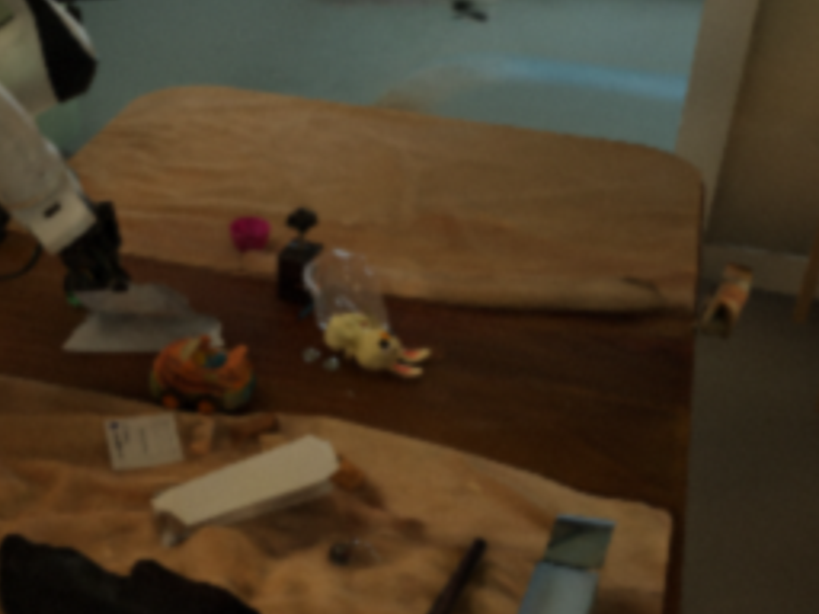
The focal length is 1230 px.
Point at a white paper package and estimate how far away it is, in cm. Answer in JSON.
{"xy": [187, 506], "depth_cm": 124.8}
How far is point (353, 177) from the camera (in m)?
1.986
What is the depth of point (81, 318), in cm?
162.4
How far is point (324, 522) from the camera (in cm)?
130.9
